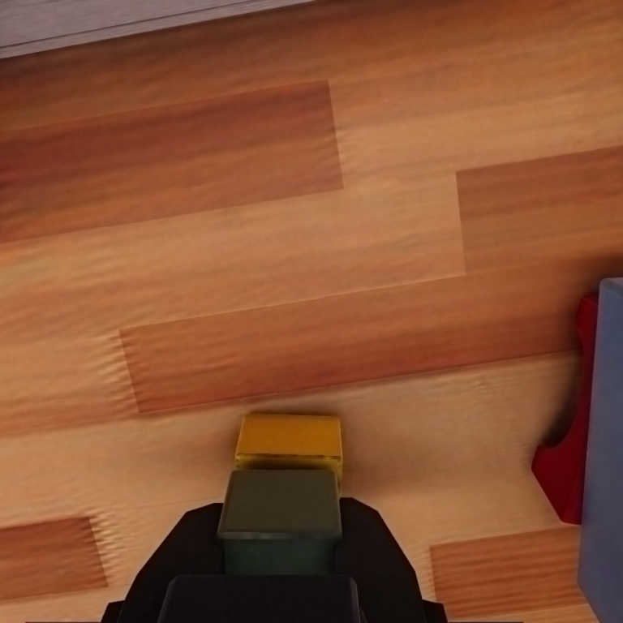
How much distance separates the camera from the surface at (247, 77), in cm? Around 17.8 cm.
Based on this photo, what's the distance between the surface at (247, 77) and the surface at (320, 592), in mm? It's about 134 mm.
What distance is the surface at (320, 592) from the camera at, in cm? That's 9.6 cm.
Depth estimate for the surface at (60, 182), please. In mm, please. I'd say 186 mm.
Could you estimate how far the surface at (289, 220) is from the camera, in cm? Roughly 18.8 cm.
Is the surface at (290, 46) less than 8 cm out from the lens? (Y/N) N
